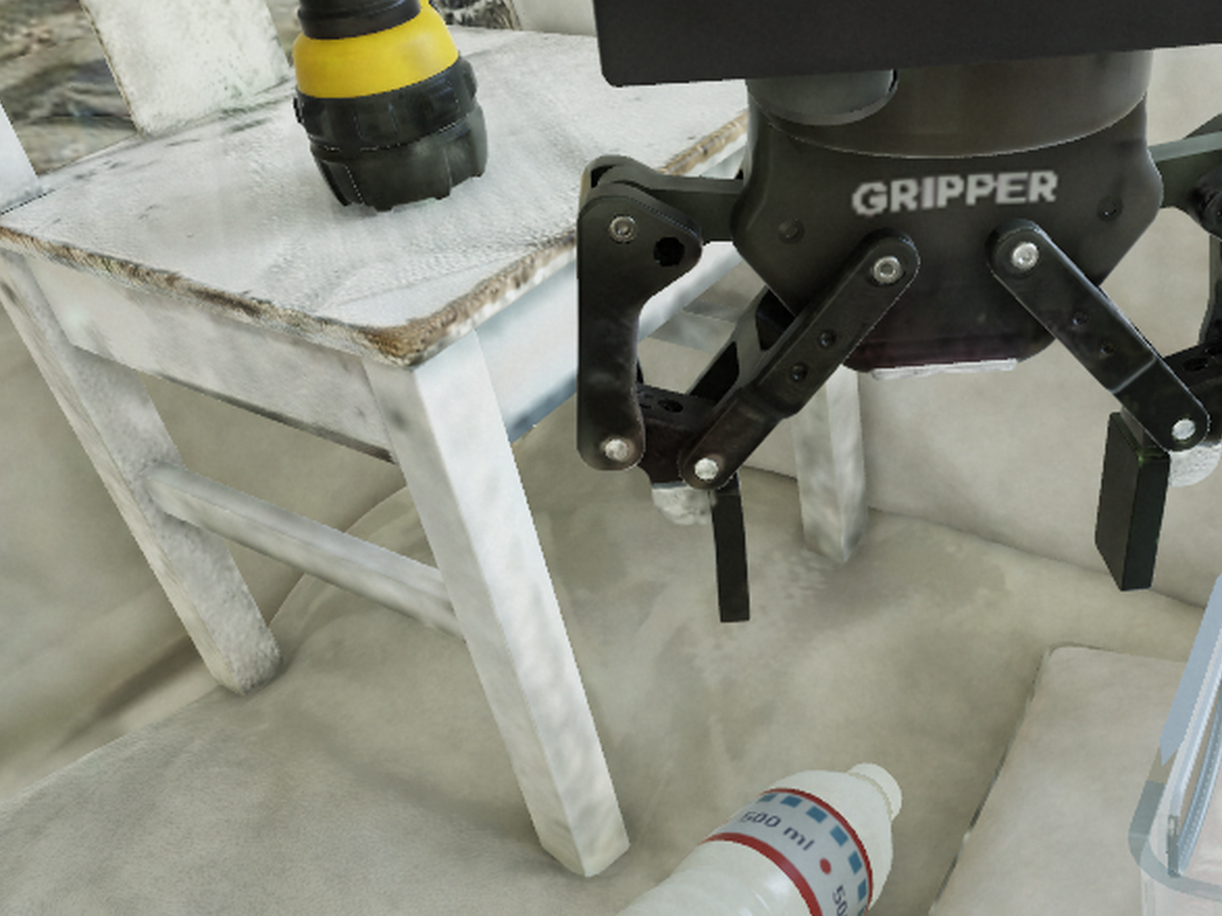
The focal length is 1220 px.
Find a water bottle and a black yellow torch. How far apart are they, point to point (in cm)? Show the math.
Water bottle: pixel (783, 867), depth ~ 45.2 cm
Black yellow torch: pixel (396, 113), depth ~ 44.2 cm
Difference in the image plane ~ 31.0 cm
Depth difference = 45.2 - 44.2 = 1.0 cm
Total distance = sqrt(difference in the image plane**2 + depth difference**2) = sqrt(31.0**2 + 1.0**2) = 31.0 cm
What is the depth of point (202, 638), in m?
0.662
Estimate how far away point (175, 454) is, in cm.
61.2
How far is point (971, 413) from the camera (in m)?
0.620
